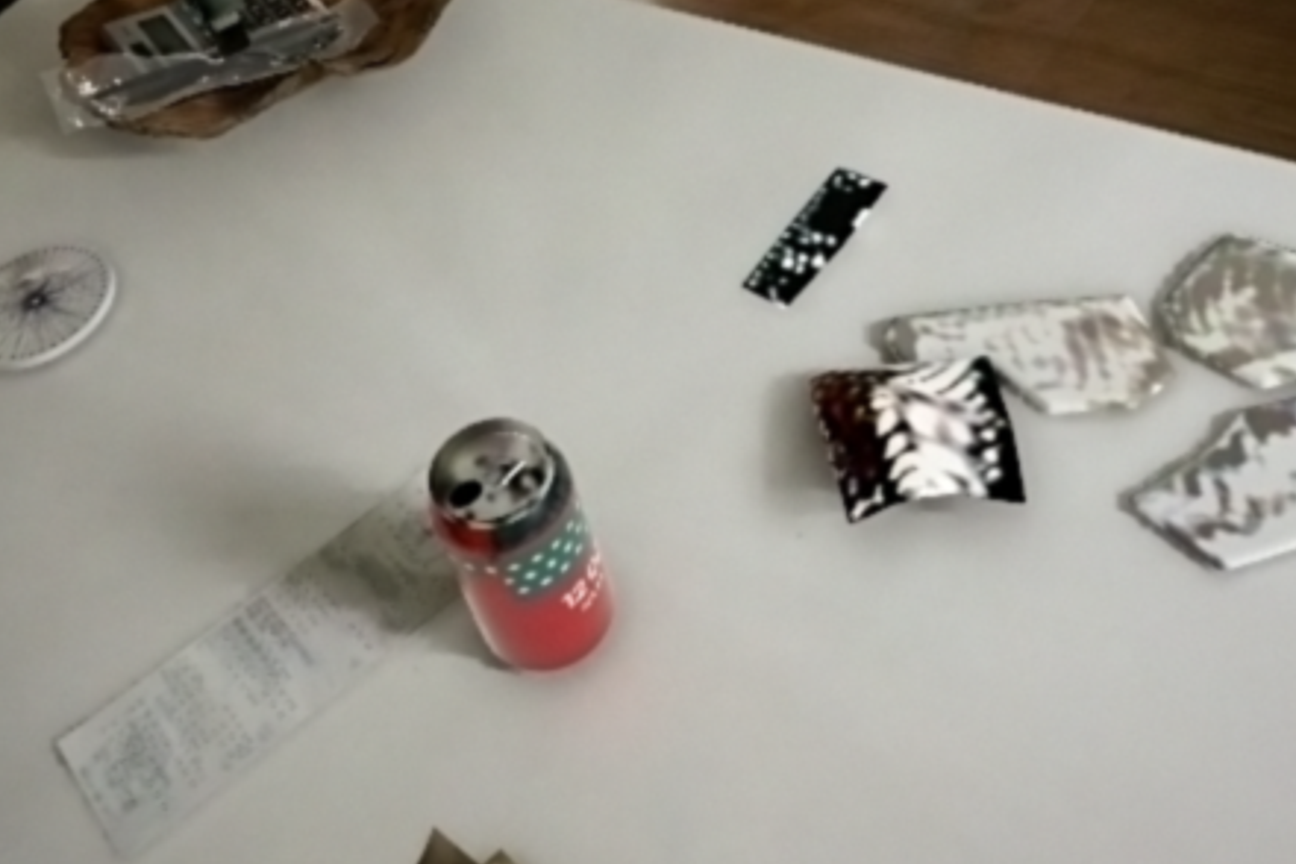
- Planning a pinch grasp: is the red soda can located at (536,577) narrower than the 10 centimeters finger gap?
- Yes.
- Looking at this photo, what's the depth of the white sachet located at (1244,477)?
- 70.6 centimeters.
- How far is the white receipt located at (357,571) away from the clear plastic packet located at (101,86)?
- 41.2 centimeters.
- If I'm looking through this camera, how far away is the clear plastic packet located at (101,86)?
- 102.2 centimeters.
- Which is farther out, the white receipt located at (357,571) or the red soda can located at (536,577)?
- The white receipt.
